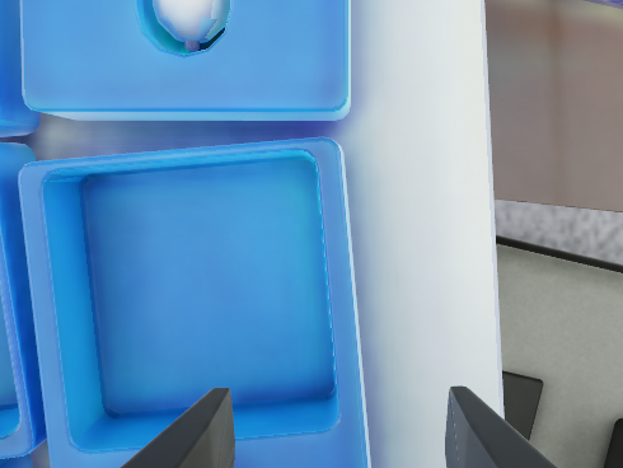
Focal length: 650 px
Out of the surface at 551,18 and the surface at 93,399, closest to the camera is the surface at 93,399.
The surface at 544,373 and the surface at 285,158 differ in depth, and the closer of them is the surface at 285,158.
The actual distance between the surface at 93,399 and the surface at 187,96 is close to 87 millimeters.
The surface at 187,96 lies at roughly 159 millimeters from the camera.
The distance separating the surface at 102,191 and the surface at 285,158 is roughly 51 millimeters.
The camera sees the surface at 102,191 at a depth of 184 millimeters.
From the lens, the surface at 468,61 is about 176 millimeters away.
